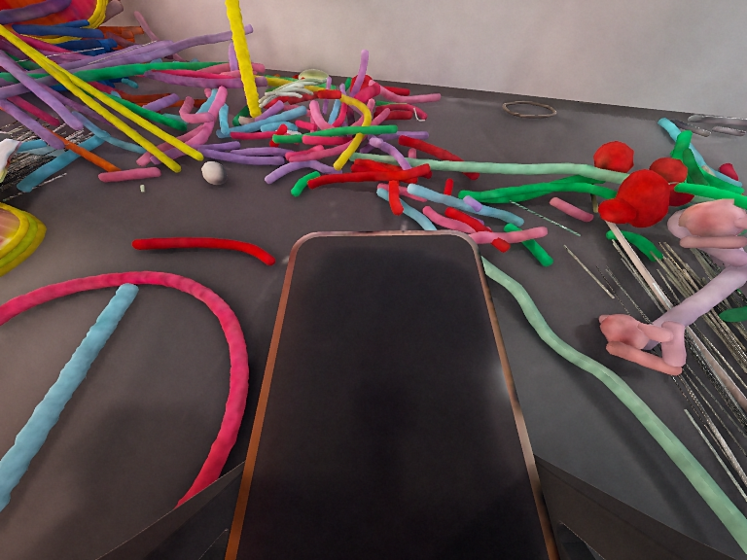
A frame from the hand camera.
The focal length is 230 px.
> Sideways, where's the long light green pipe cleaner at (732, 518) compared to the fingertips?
Best guess: 0.129 metres to the right.
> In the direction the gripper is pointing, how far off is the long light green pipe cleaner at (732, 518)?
Approx. 0.012 metres.
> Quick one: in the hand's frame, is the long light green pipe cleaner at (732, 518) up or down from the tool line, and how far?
Shift 0.030 metres down.
